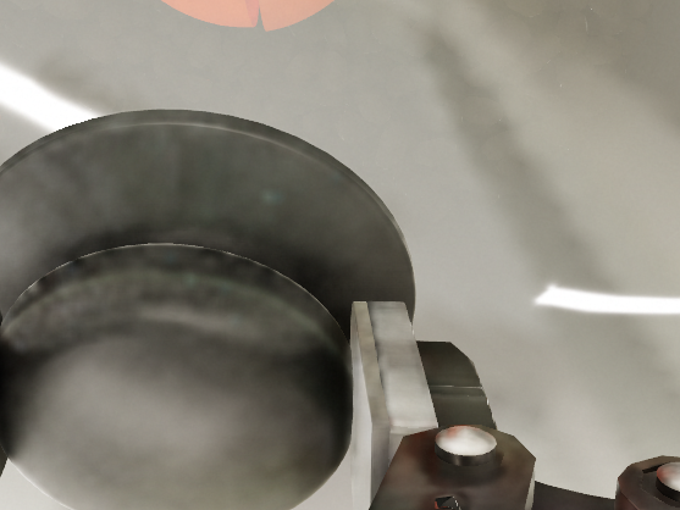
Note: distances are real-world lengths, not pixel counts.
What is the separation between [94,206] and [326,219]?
28mm

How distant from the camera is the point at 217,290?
0.441ft

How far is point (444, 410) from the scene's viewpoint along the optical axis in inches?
5.07

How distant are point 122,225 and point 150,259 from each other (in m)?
0.012

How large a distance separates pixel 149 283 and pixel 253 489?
31 millimetres

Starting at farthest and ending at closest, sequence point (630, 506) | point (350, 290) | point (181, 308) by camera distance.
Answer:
point (350, 290)
point (181, 308)
point (630, 506)

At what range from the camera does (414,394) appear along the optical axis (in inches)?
4.88

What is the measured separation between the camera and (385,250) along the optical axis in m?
0.155

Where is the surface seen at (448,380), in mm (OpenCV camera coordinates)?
(12, 14, 136)

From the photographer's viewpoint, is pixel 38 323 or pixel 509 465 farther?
pixel 38 323

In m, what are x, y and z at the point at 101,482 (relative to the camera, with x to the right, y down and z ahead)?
(-0.029, 0.027, 0.146)

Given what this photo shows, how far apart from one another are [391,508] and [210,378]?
0.131 ft

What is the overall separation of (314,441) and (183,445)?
0.051ft

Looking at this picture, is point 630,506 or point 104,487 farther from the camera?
point 104,487

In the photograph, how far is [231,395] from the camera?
0.137m

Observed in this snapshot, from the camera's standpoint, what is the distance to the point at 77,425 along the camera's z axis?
0.459ft

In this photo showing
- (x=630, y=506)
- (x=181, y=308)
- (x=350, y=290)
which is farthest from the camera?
(x=350, y=290)

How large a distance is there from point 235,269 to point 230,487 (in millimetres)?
28

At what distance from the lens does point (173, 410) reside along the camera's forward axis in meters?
0.138

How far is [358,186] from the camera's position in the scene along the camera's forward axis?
14.9cm

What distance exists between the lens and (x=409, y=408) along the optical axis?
0.121m

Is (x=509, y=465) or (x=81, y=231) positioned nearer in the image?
(x=509, y=465)

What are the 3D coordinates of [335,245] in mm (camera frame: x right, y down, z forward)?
(-1, -1, 152)
